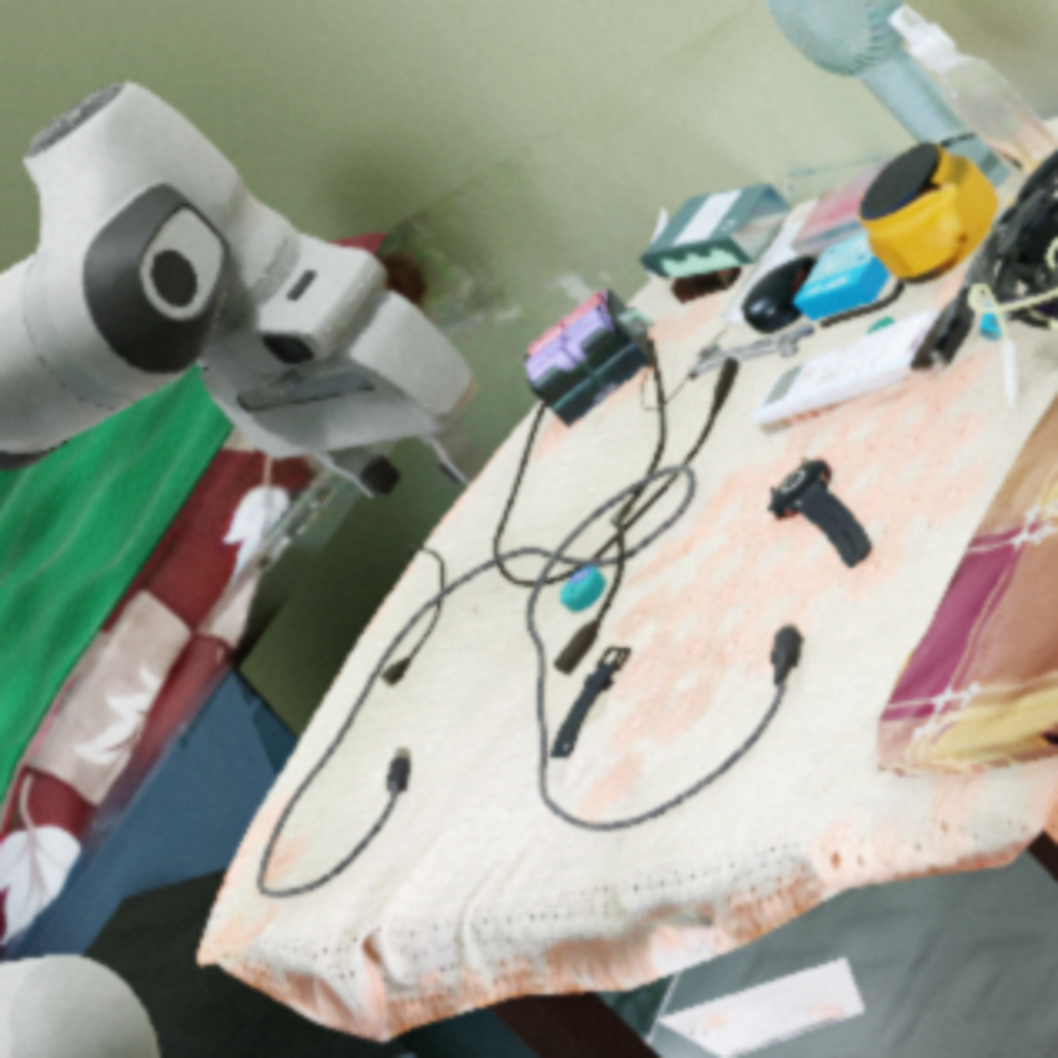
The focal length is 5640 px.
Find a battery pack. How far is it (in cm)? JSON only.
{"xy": [609, 355], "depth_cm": 377.8}
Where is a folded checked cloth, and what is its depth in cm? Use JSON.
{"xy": [1052, 605], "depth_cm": 302.8}
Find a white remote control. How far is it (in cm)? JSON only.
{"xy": [896, 352], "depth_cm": 345.0}
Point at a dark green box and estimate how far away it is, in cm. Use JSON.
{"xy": [712, 231], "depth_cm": 375.8}
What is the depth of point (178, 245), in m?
2.998
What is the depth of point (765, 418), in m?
3.533
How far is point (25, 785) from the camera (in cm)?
394.6
